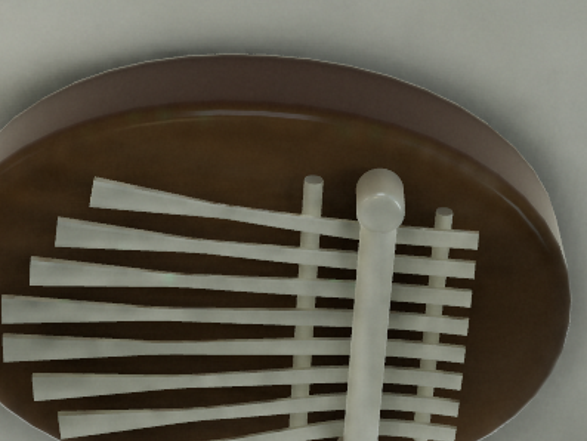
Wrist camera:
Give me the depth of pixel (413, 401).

18.4 cm

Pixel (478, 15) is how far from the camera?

18.3 cm

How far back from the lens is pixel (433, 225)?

17.6 cm

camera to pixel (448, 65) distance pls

18.6 cm

